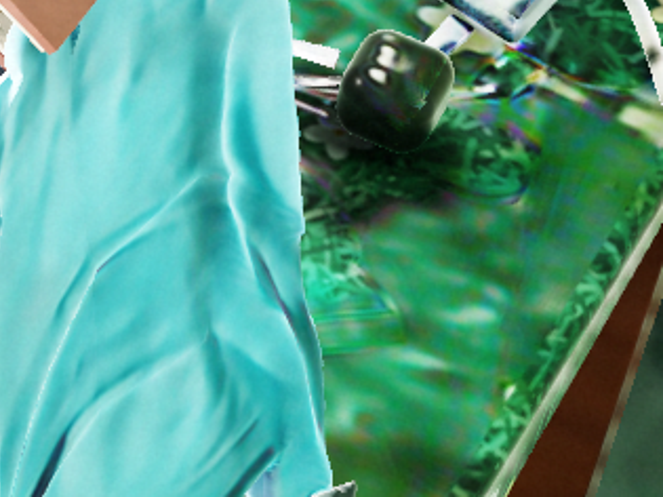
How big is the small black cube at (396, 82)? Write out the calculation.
True size ≈ 4.5 cm
Opposite edges: (372, 142), (415, 40)
Apparent size = √((415 - 372)² + (142 - 40)²) = 111 px
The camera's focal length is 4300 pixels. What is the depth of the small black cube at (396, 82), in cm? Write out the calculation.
Depth = focal length · true size / apparent size = 4300 · 4.5 / 111 = 174.3 cm
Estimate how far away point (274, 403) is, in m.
1.303
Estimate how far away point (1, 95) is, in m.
1.148
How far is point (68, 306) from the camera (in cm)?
120.2
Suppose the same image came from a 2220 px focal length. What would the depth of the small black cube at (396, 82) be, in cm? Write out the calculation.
Depth = focal length · true size / apparent size = 2220 · 4.5 / 111 = 90.0 cm
